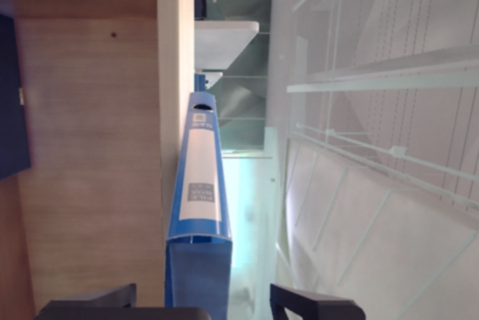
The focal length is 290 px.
The gripper should point straight at the surface at 164,149. How far must it move in each in-plane direction in centimeters? -> left 3.5cm, then up 9.3cm
left shift needed to align gripper with the surface at 168,134? Answer yes or no. -> yes
You're trying to reach the surface at 165,138. Move left or right? -> left
What's the camera depth reading for the surface at 165,138 in centimeters? -> 26.2cm
How far ahead of the fingertips, along the approach axis, is the surface at 164,149 in centimeters? -> 7.4cm
How far vertically does the surface at 165,138 sit from the gripper's forward line, in the gripper's own frame in centimeters? -> up 10.4cm
Robot, how far forward along the gripper's axis is the surface at 168,134 from your fingertips in centimeters? -> 7.2cm
